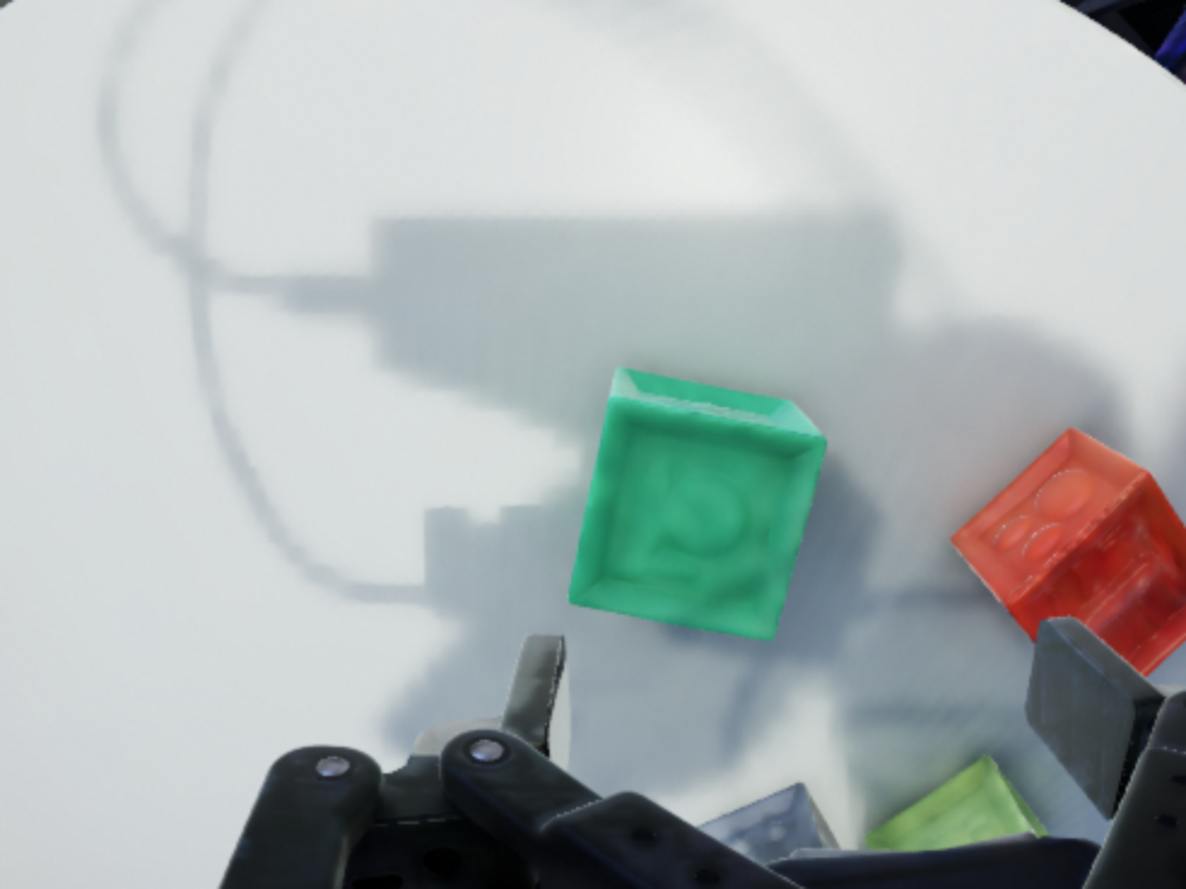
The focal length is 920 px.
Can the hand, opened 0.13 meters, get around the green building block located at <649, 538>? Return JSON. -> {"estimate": true}
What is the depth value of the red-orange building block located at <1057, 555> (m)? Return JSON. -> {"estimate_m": 0.221}
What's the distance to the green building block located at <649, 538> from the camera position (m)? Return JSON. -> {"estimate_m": 0.224}
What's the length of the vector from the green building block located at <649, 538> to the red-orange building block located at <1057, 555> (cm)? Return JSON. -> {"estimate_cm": 10.7}
